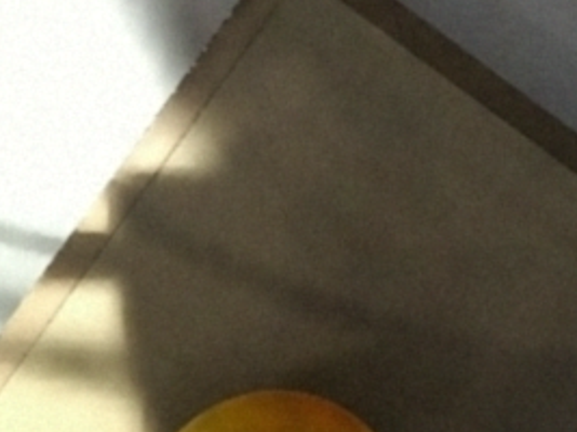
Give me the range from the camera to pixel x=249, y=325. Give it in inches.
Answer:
roughly 6.6 inches
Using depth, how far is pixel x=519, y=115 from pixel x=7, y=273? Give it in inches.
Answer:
roughly 6.5 inches
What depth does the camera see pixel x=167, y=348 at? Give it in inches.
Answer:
roughly 6.5 inches
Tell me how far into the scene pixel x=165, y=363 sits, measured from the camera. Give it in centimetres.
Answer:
roughly 16.6 centimetres
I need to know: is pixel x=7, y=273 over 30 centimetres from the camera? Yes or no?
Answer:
no
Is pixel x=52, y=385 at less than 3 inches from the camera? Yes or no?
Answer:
no
